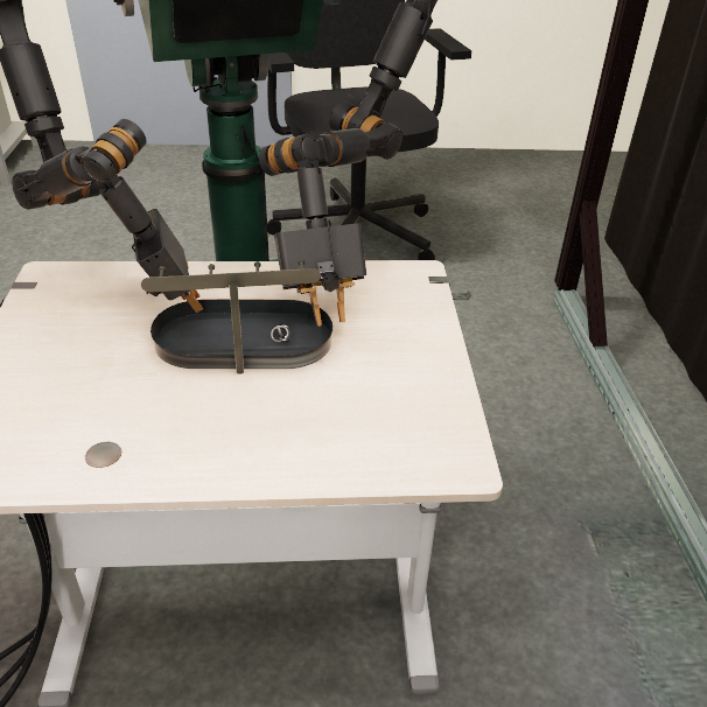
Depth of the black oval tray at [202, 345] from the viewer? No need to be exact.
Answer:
1.2 metres
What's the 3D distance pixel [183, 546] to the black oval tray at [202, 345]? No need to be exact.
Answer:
0.4 metres
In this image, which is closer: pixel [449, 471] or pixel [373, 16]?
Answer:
pixel [449, 471]
